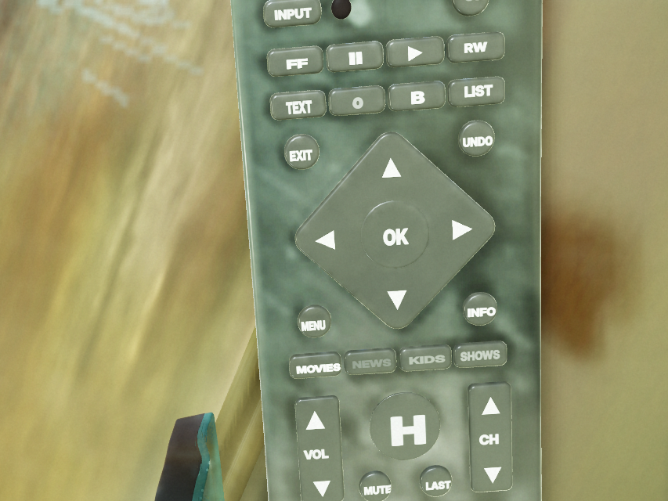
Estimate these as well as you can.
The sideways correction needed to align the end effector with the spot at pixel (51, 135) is 97 millimetres to the left.
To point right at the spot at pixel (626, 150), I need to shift 40 millimetres to the right and 50 millimetres up.
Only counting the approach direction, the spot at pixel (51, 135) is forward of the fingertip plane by 98 millimetres.
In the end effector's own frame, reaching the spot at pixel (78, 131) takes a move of 87 millimetres to the left, 46 millimetres up and 89 millimetres forward.
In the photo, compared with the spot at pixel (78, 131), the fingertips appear lower.
